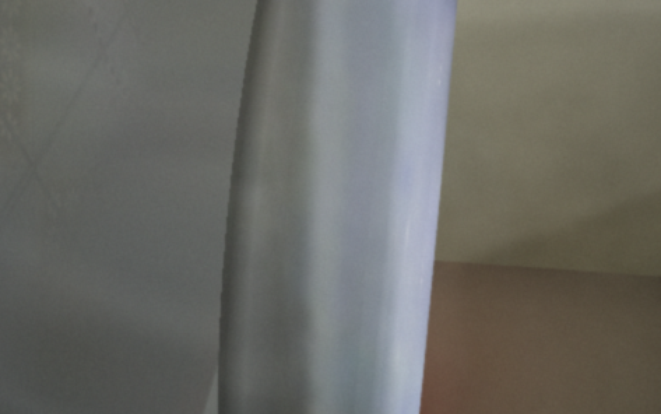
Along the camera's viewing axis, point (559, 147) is 60.8 centimetres out.
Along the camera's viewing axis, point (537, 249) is 71.8 centimetres out.
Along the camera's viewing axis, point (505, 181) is 65.0 centimetres out.
